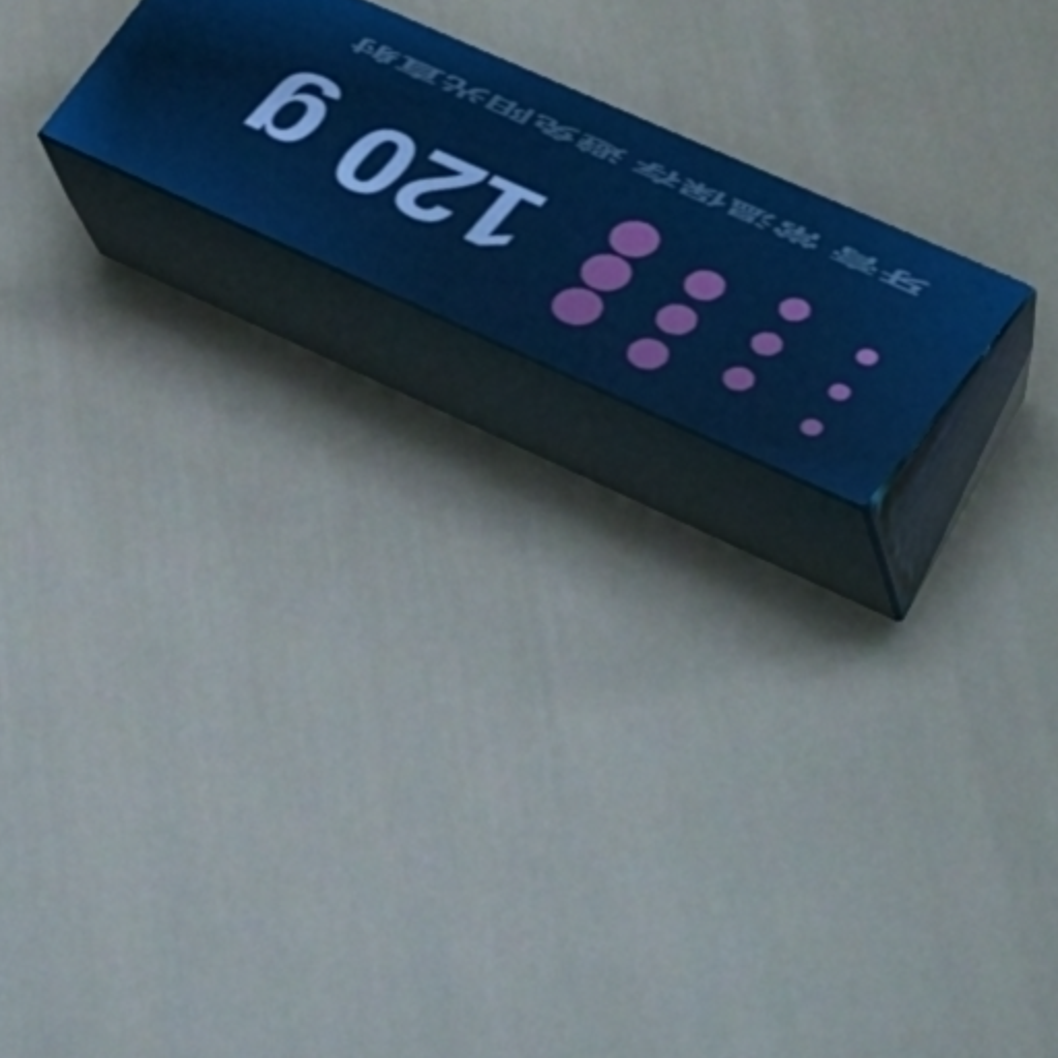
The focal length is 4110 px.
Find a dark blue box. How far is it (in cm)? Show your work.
Location: (346, 249)
Endpoints: (98, 53), (987, 464)
Size in the image = sqrt((987 - 98)^2 + (464 - 53)^2) = 979 px
Physical size ≈ 17.0 cm
Distance = focal length * physical size / size in the image = 4110 * 17.0 / 979 = 71.4 cm
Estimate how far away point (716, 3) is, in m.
0.785
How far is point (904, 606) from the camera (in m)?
0.700
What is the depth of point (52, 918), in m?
0.670
